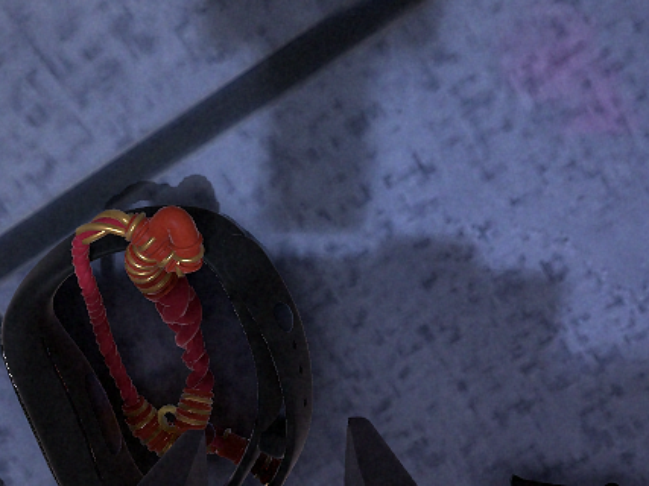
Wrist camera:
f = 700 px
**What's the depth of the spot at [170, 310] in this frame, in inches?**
5.2

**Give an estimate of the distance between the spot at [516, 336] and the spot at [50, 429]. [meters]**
0.096

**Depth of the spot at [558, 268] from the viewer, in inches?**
5.8

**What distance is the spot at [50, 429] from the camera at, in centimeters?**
13.1

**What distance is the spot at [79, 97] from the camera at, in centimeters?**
13.3

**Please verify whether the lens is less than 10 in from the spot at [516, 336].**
Yes.

